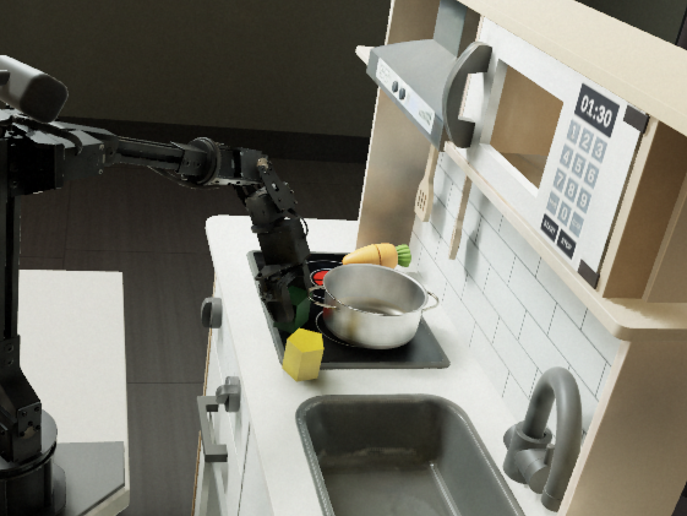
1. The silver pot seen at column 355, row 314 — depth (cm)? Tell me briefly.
Its depth is about 95.6cm.
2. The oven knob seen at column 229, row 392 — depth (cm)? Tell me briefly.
Its depth is about 96.3cm.
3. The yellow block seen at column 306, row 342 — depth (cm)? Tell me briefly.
Its depth is about 90.1cm.
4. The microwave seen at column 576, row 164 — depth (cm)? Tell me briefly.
Its depth is about 61.2cm.
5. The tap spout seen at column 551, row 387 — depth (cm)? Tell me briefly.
Its depth is about 75.3cm.
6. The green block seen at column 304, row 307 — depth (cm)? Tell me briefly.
Its depth is about 99.0cm.
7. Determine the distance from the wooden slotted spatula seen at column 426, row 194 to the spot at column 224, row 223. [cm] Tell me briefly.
They're about 30.2cm apart.
